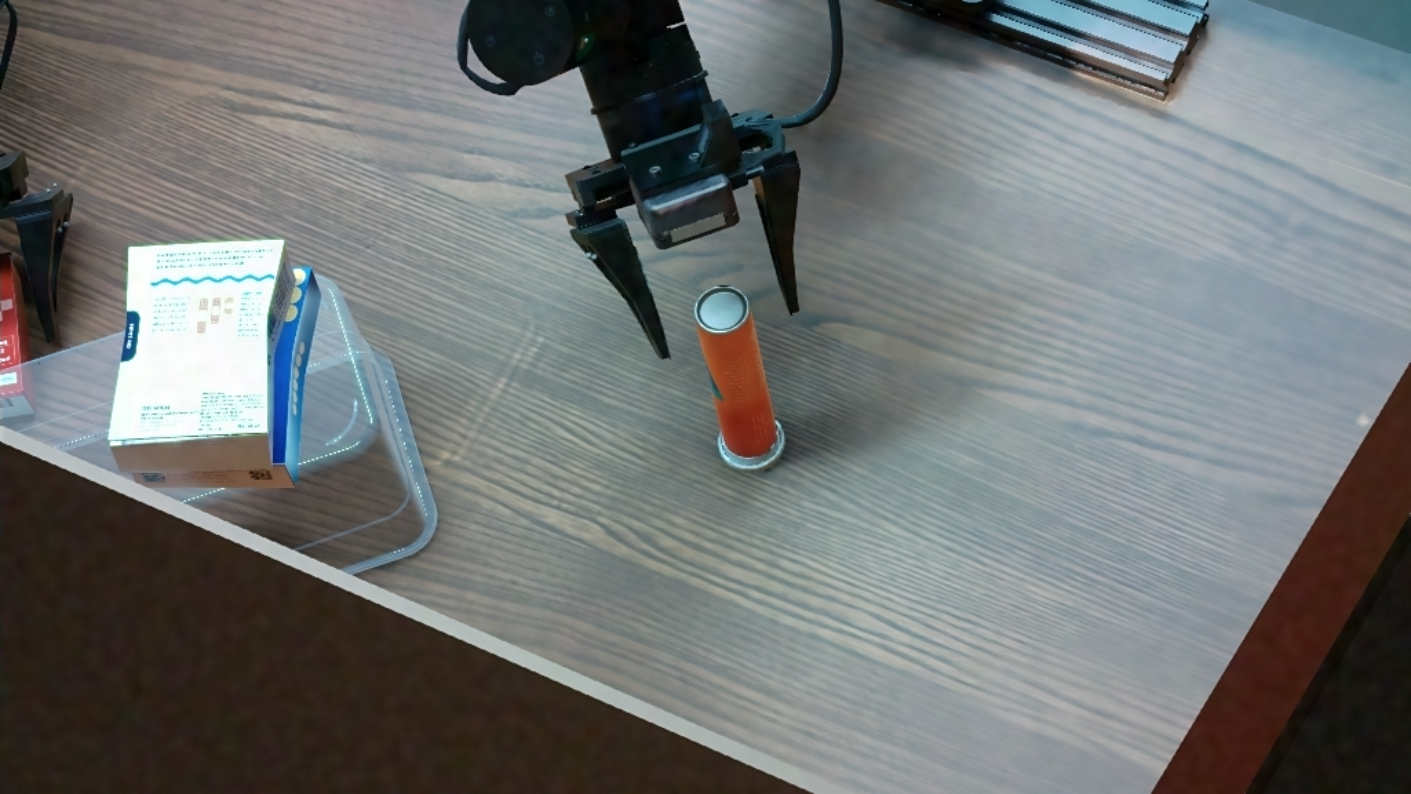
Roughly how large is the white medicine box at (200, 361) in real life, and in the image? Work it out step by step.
Real size ≈ 11.5 cm
Opposite edges: (189, 472), (214, 242)
Apparent size = √((214 - 189)² + (472 - 242)²) = 231 px
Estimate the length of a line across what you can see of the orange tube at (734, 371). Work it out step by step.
Real size ≈ 2.8 cm
Opposite edges: (708, 378), (762, 365)
Apparent size = √((762 - 708)² + (378 - 365)²) = 56 px
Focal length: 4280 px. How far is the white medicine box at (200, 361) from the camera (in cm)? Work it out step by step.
Distance from the camera = focal length · real size / apparent size = 4280 · 11.5 / 231 = 213.1 cm
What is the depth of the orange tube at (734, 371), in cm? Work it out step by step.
Distance from the camera = focal length · real size / apparent size = 4280 · 2.8 / 56 = 214.0 cm
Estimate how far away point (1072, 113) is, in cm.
230.6
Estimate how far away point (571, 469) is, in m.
2.23
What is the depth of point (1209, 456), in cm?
218.9
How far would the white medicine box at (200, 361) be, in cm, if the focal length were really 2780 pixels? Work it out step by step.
Distance from the camera = focal length · real size / apparent size = 2780 · 11.5 / 231 = 138.4 cm
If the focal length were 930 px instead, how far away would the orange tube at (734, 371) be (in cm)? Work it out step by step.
Distance from the camera = focal length · real size / apparent size = 930 · 2.8 / 56 = 46.5 cm
